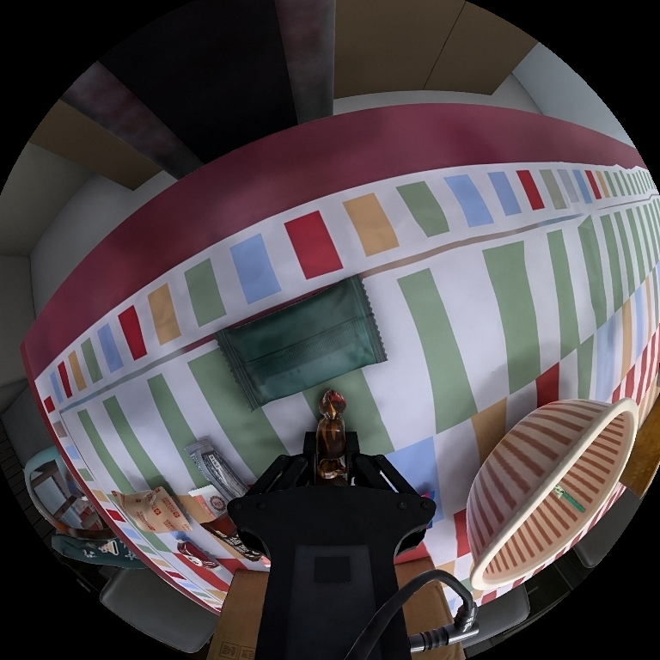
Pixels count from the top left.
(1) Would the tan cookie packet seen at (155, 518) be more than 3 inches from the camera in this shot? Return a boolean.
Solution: True
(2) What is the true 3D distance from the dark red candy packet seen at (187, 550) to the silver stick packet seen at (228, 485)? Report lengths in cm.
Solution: 15.5 centimetres
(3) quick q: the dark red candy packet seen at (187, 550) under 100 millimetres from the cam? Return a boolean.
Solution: False
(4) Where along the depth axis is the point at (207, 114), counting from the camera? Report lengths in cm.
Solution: 10.9 centimetres
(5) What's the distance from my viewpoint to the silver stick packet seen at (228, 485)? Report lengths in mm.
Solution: 145 millimetres
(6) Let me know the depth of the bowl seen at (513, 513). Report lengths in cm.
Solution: 8.5 centimetres
